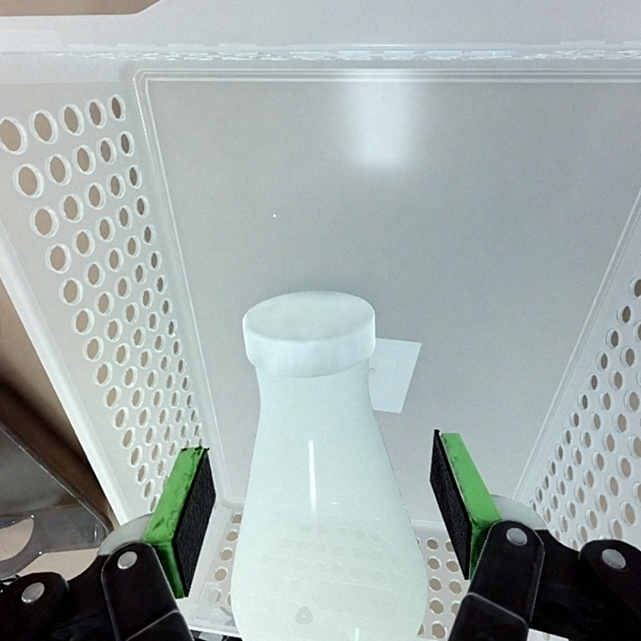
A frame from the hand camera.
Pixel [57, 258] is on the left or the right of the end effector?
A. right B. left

B.

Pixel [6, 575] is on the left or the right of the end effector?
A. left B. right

A.

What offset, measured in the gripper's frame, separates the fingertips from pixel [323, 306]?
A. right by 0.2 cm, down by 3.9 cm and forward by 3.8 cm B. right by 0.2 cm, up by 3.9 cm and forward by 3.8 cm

B.

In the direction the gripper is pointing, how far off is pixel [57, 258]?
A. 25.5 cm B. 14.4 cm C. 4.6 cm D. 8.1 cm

D.

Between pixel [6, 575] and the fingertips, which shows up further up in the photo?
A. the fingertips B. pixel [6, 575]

A.

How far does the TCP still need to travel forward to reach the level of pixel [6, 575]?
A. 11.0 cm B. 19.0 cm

A.

